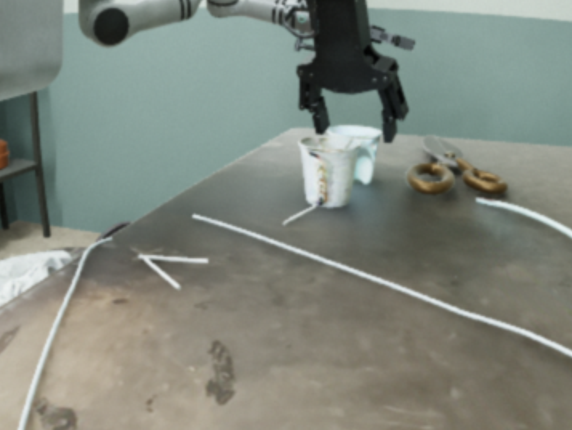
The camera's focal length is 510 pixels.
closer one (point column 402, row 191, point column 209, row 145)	point column 402, row 191
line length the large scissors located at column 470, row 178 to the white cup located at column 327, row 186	6 inches
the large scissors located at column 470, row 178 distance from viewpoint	18 inches
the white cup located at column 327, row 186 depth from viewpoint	16 inches
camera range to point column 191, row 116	86 inches
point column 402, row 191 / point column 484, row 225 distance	4 inches
